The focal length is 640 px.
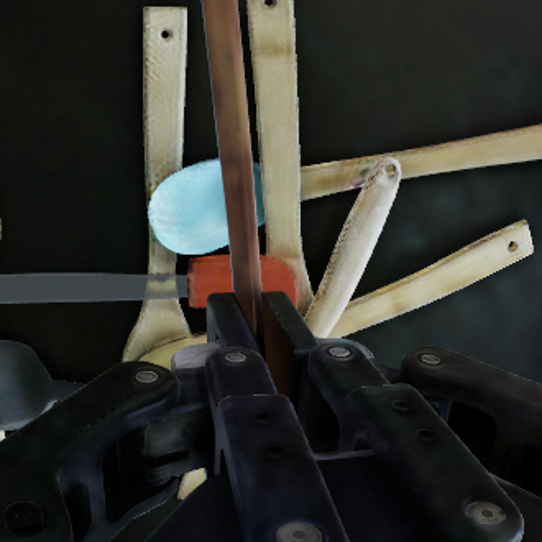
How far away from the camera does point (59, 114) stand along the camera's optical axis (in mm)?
398

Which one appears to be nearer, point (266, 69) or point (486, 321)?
point (266, 69)

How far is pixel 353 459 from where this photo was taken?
99mm

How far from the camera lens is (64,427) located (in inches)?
3.82

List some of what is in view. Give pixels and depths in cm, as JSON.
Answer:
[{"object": "wooden spoon", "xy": [240, 224], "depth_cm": 17.3}, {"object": "utensil", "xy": [215, 268], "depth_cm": 41.5}]

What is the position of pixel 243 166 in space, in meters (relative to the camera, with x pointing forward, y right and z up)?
(0.178, -0.007, 0.029)

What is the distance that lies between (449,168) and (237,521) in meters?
0.36

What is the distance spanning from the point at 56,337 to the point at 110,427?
1.234 feet

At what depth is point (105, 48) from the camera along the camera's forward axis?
385mm

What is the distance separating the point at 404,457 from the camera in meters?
0.09

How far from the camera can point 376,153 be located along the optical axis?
0.41 m

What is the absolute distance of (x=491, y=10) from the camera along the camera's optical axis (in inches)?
14.94

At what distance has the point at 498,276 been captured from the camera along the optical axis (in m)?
0.44

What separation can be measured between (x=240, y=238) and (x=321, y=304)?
242mm

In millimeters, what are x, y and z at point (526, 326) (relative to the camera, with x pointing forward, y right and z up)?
(452, 191, -38)
